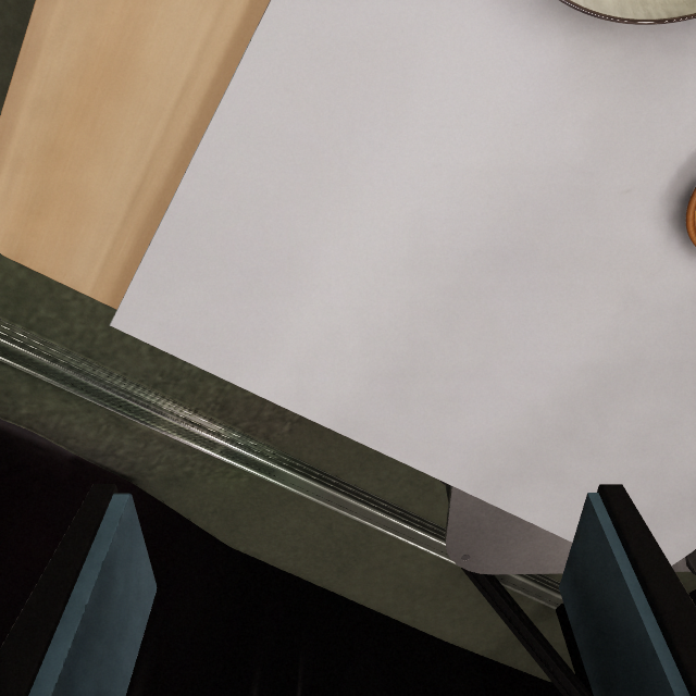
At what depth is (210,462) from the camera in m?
1.358

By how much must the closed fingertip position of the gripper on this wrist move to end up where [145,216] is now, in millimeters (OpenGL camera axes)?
(-124, 117, -252)

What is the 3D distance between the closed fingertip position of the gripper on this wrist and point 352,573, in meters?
1.555

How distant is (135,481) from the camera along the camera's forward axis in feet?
4.553

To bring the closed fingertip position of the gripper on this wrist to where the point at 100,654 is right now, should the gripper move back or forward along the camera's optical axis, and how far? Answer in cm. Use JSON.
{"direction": "back", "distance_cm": 2.2}

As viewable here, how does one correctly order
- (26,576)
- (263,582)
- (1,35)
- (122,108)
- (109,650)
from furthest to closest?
(263,582)
(26,576)
(1,35)
(122,108)
(109,650)

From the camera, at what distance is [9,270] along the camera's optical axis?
1.091 metres

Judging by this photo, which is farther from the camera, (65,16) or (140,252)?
(140,252)

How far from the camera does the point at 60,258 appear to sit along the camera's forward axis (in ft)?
1.272

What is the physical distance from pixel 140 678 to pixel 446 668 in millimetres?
874

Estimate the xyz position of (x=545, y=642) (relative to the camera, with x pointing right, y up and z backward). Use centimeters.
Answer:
(44.6, -66.5, -140.2)

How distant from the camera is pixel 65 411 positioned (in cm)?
127.3

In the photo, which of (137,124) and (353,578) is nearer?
(137,124)

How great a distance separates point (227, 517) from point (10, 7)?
107.1 cm

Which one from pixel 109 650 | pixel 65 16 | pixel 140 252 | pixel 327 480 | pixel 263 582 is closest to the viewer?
pixel 109 650

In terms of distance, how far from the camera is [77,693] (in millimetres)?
91

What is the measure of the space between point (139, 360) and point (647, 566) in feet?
3.913

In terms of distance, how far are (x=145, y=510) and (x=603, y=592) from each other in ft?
4.572

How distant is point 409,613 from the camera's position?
1.681 m

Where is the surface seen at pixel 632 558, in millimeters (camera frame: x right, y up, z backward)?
(46, -34, -101)

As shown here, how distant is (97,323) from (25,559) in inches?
18.12

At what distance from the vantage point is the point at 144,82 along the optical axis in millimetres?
330

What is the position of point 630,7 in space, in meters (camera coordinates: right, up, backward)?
(0.124, 0.150, -0.273)

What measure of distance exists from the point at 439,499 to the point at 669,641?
138.5 cm

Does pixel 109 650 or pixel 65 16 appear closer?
pixel 109 650

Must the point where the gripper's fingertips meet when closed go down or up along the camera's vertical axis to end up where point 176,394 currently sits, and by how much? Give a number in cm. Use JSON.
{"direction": "down", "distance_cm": 5.5}

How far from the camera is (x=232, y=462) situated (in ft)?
4.223
